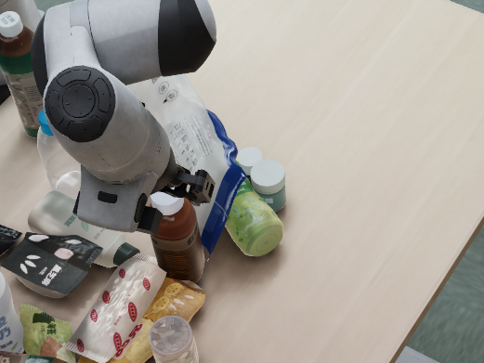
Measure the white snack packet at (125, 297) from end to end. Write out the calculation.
Actual size ≈ 16.0 cm
Edges: (86, 357), (153, 257)
Size in pixels = √((153 - 86)² + (357 - 257)²) = 120 px
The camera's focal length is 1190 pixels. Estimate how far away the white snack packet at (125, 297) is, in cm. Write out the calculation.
Depth = focal length × actual size / size in pixels = 1190 × 16.0 / 120 = 158.7 cm
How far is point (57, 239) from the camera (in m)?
1.55
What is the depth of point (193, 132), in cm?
154.7
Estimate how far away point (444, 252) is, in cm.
154.6
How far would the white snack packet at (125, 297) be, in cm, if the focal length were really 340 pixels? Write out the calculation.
Depth = focal length × actual size / size in pixels = 340 × 16.0 / 120 = 45.3 cm
